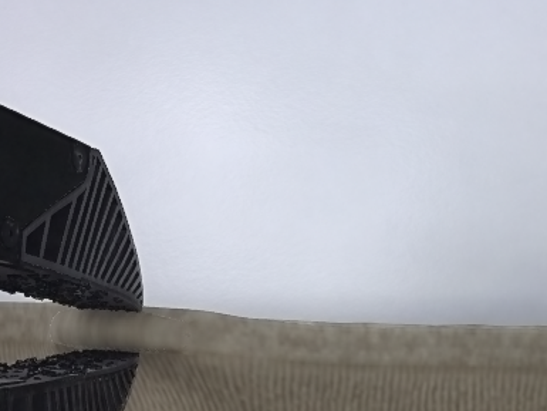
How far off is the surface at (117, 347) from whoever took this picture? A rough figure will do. 20cm
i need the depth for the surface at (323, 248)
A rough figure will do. 32cm
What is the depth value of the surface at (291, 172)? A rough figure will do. 35cm
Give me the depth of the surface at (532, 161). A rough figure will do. 32cm
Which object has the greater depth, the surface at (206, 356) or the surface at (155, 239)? the surface at (155, 239)
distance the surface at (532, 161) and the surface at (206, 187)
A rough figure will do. 14cm
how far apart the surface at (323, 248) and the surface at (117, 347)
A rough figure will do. 14cm
